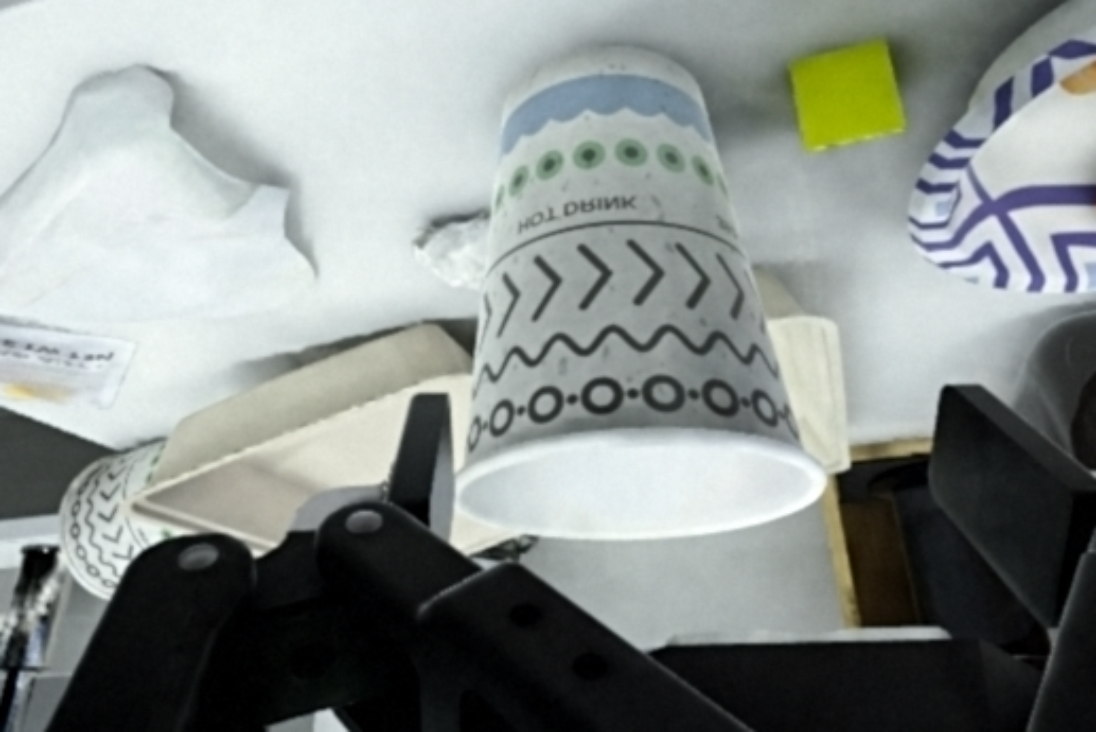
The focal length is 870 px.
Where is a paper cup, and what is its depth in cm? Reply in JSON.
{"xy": [577, 397], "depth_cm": 17.9}
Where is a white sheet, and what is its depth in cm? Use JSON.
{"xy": [62, 253], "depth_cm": 27.9}
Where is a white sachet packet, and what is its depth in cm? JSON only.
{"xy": [73, 376], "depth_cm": 43.2}
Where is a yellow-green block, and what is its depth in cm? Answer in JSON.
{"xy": [865, 83], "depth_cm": 23.4}
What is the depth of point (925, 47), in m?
0.242
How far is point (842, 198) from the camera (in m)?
0.308
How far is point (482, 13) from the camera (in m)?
0.228
